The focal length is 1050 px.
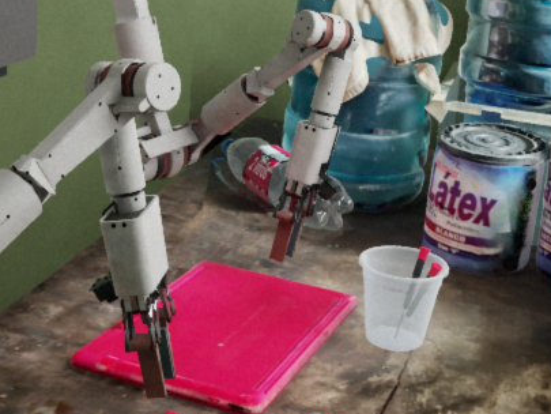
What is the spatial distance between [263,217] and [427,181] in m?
0.401

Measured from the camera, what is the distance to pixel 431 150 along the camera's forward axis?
2203mm

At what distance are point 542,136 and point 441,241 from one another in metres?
0.231

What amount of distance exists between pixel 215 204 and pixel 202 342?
0.541 meters

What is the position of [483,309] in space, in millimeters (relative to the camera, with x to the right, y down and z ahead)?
(297, 147, 1507)

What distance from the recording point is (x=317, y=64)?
1752 millimetres

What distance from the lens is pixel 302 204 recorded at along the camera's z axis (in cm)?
148.4

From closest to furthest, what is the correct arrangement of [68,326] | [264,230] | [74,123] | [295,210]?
1. [74,123]
2. [68,326]
3. [295,210]
4. [264,230]

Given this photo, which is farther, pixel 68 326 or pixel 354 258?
pixel 354 258

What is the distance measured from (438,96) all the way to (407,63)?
0.090 metres

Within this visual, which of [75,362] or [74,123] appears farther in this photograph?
[75,362]

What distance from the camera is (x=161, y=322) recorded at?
1.122m

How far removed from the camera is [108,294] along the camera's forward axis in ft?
3.558

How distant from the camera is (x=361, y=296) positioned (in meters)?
1.517

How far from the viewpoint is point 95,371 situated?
1229 millimetres

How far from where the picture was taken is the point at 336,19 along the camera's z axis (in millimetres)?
1417

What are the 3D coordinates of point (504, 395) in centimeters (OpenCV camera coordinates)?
(27.4, 22.6, 126.8)

